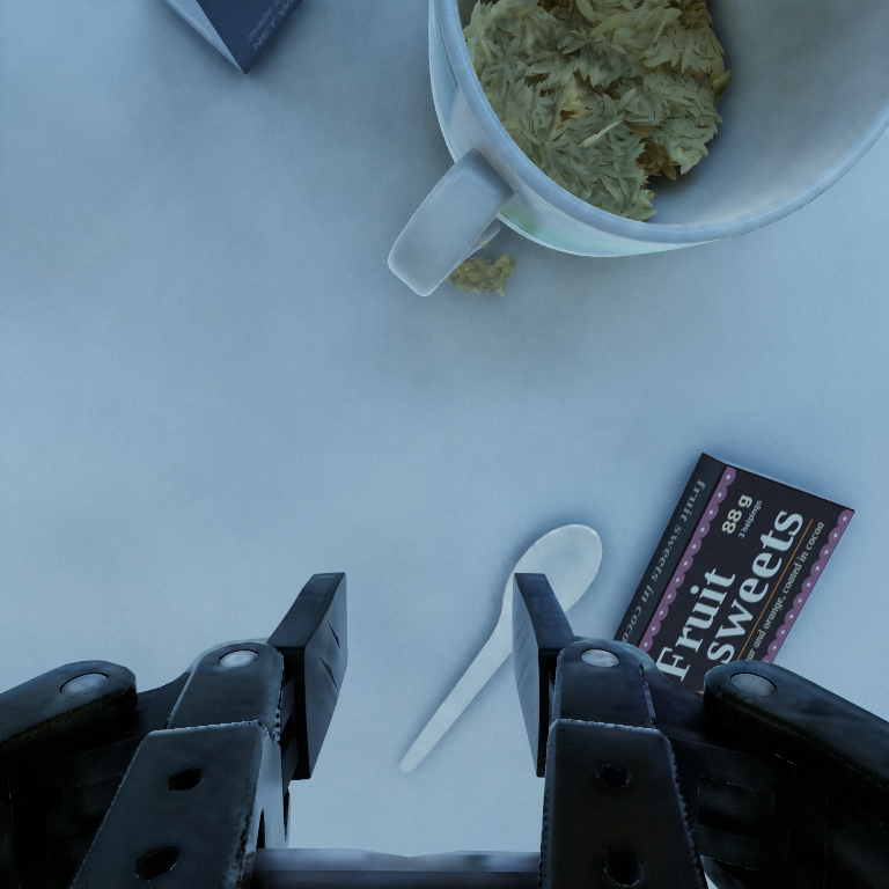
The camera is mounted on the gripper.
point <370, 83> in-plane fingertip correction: Left 2.3 centimetres and up 15.7 centimetres
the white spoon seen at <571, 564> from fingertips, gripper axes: Right 6.0 centimetres, down 3.1 centimetres and forward 12.1 centimetres
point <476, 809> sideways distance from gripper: Right 2.0 centimetres
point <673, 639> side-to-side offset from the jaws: Right 10.3 centimetres
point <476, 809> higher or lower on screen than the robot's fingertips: Lower
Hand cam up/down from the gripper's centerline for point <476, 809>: Down
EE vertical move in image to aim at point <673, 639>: Down
